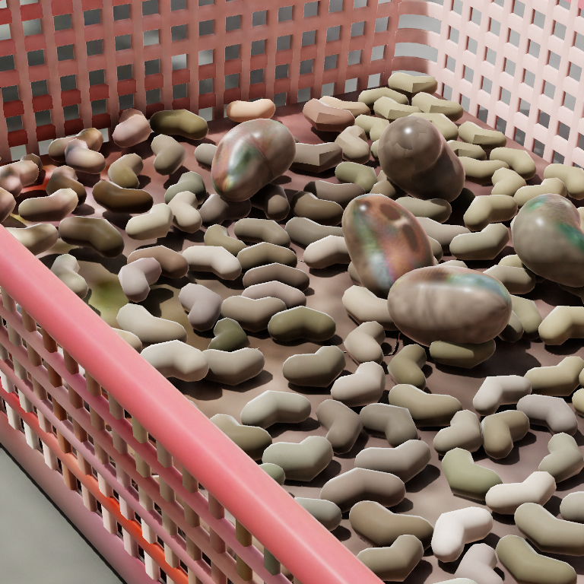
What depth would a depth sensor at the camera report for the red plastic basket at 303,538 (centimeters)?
36 cm.
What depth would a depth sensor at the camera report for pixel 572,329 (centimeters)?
54 cm.
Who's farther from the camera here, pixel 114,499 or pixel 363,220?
Pixel 363,220.
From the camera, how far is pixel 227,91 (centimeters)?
66 cm.
